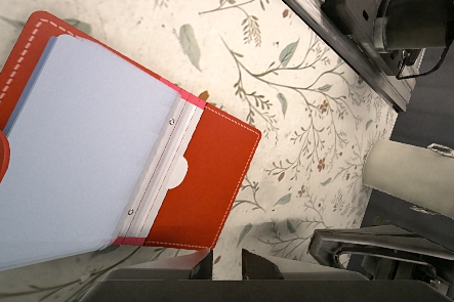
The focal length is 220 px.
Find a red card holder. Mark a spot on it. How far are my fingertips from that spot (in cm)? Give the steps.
Where the fingertips would meet: pixel (227, 265), depth ~ 11.2 cm
Red card holder: pixel (52, 184), depth ~ 8.9 cm
Ahead = object depth - fingertip depth = 8.9 - 11.2 = -2.3 cm
Right of the fingertips ~ -7.2 cm
Down from the fingertips ~ -4.8 cm
Distance = sqrt(ahead**2 + right**2 + down**2) = sqrt((-2.3)**2 + (-7.2)**2 + (-4.8)**2) = 9.0 cm
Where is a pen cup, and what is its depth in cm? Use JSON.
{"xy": [448, 170], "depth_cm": 30.1}
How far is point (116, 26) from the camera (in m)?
0.113
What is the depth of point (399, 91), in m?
0.423
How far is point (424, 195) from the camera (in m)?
0.315
